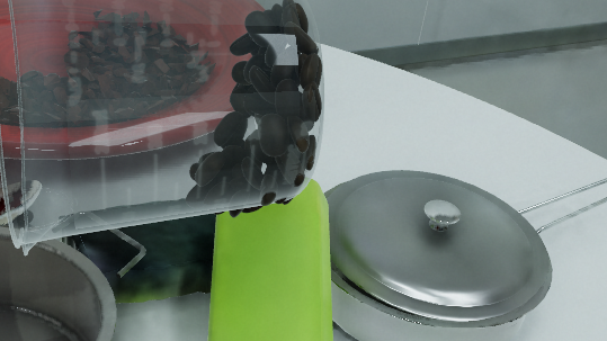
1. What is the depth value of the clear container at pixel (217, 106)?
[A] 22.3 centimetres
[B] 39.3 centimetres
[A]
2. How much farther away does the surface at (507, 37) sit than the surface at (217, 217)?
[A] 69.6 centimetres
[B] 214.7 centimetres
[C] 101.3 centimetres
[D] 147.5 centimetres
[A]
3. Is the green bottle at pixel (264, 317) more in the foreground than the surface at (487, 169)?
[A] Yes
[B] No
[A]
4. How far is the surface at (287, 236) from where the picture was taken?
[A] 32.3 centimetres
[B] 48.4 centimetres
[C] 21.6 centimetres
[A]
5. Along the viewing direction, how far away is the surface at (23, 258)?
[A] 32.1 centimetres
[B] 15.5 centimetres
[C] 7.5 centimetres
[A]
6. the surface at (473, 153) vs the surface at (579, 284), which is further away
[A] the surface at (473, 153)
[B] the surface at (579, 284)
[A]
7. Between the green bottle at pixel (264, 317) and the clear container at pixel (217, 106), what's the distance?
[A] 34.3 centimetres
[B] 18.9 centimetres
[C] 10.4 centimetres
[C]
